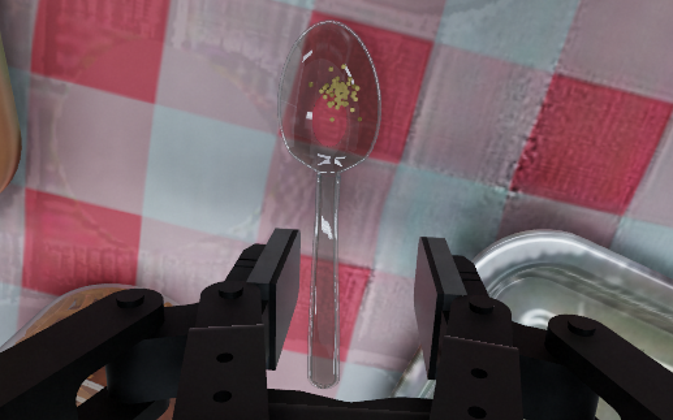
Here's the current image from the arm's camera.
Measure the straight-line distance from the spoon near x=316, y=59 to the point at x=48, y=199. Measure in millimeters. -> 106 millimeters
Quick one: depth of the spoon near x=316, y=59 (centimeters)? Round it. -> 17 centimeters
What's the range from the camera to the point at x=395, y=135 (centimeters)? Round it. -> 18 centimeters
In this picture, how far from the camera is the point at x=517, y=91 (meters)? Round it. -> 0.17 meters
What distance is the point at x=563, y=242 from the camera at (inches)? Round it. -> 7 inches
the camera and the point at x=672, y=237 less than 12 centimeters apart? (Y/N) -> N
